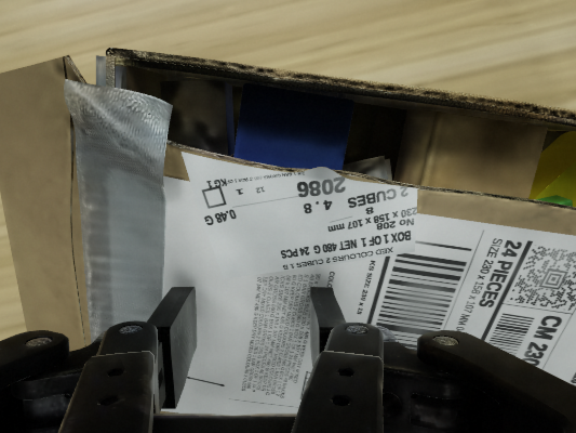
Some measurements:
the point at (540, 48) observed depth: 259 mm.
farther target (the point at (276, 51), the point at (441, 115)): The point at (276, 51).
the point at (562, 159) vs the point at (223, 236) closest: The point at (223, 236).
the point at (110, 253) depth from viewpoint: 143 mm.
the point at (290, 292) distance from lens: 151 mm.
